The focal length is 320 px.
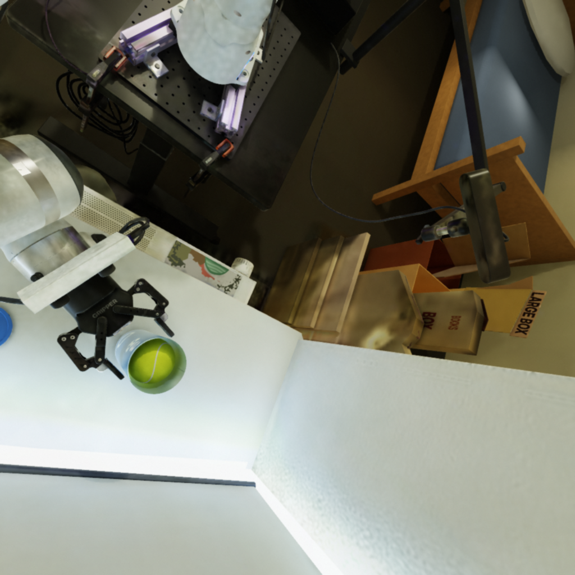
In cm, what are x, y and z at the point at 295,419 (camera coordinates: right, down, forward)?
(1.7, 27.4, 66.6)

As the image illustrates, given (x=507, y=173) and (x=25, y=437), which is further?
(x=507, y=173)

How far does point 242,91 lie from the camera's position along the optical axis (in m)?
0.724

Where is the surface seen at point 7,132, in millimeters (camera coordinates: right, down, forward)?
(-982, -541, 1122)

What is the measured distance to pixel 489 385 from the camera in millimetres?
412

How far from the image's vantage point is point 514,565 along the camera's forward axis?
319mm

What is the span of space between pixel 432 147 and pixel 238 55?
5.264 feet

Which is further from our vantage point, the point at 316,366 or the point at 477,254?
the point at 316,366

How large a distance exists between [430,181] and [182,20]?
1.526m

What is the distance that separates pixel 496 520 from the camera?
0.346 m

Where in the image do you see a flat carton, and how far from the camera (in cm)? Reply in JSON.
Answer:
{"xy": [340, 274], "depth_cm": 131.1}

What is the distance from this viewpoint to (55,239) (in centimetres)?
41.6

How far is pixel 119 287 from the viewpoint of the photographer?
483 mm

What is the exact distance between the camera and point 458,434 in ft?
1.357

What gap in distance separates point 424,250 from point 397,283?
2.430 ft

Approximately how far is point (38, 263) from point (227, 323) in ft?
1.172

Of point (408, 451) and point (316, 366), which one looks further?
point (316, 366)

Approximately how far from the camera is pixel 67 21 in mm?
600
